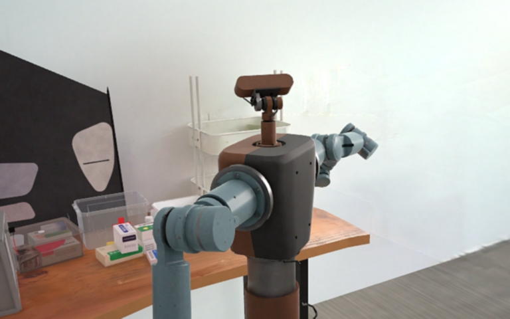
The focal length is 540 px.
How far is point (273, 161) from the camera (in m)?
1.30
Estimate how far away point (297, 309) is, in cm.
153.3
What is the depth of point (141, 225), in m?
2.07
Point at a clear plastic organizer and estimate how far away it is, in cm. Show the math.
Pixel: (42, 256)
Opposite edges: (47, 242), (52, 265)
Size in the image = √((52 − 47)² + (265 − 242)²) = 24 px
Real size ≈ 8.9 cm
Distance = focal length × real size / size in the image = 540 × 8.9 / 24 = 200.2 cm
